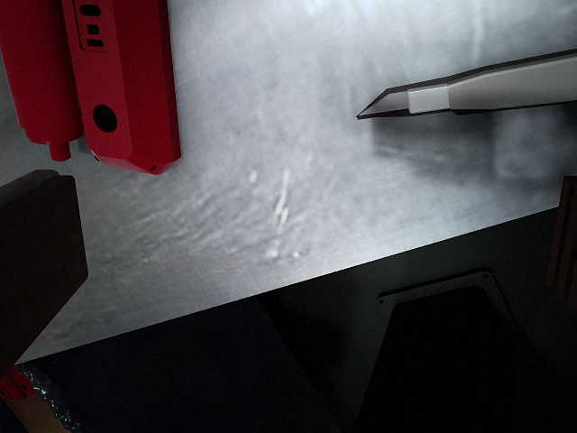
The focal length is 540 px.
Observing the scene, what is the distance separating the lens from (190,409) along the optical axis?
0.677m

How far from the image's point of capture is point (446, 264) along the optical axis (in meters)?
0.766

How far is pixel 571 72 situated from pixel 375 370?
57.8 centimetres

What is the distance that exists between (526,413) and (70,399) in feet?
2.161

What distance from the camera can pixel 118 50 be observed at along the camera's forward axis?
0.203 metres

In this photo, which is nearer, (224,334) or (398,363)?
(398,363)

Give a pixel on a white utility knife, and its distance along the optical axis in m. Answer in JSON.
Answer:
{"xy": [520, 75], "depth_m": 0.171}

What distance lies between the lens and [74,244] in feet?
0.303

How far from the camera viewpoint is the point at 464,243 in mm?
742

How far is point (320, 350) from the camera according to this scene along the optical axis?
3.032ft

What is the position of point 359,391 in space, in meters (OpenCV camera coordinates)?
(0.122, 0.300, 0.935)

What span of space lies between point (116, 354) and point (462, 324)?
420 millimetres

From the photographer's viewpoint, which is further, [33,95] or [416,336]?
[416,336]

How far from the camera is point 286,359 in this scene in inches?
34.16

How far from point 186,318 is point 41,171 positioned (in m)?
0.651

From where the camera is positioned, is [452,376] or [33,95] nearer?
[33,95]

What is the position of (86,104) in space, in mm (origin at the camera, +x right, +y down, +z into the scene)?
(-82, -45, 219)

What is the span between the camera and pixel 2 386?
95.0 centimetres
